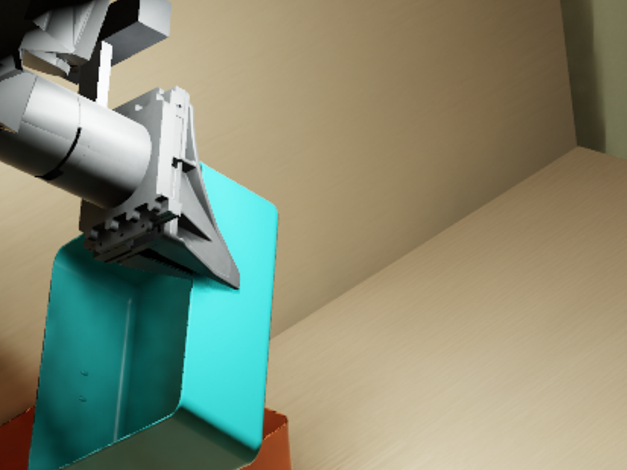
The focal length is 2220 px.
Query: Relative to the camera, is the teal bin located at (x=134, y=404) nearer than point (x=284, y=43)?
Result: Yes
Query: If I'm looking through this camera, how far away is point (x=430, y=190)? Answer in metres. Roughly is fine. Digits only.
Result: 2.0
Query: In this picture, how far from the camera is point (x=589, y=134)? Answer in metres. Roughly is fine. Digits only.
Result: 2.2
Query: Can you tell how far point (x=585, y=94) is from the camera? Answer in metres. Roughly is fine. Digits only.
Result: 2.2
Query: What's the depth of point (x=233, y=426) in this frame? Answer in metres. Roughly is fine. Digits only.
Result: 1.4
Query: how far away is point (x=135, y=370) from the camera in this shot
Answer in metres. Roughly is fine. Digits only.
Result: 1.6
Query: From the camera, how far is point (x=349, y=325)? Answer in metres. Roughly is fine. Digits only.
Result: 1.9
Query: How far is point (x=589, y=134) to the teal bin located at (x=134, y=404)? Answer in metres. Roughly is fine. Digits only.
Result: 0.8
